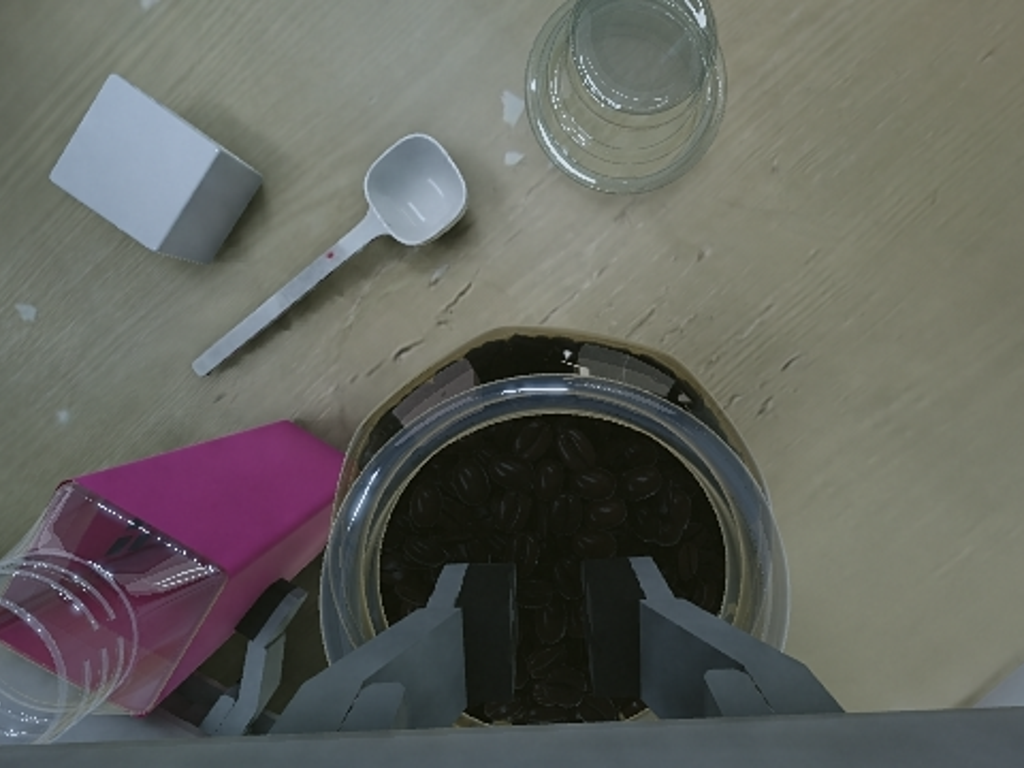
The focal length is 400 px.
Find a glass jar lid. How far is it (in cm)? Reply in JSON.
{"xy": [613, 99], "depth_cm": 16.1}
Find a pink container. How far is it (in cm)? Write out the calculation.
Position in the image: (150, 525)
Endpoints: (48, 503), (187, 677)
Apparent size = sqrt((187 - 48)^2 + (677 - 503)^2) = 223 px
True size ≈ 6.9 cm
Depth = focal length * true size / apparent size = 400 * 6.9 / 223 = 12.4 cm
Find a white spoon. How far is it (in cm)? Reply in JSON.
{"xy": [427, 205], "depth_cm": 20.6}
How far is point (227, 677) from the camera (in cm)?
22.8
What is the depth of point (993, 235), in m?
0.21
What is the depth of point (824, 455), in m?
0.22
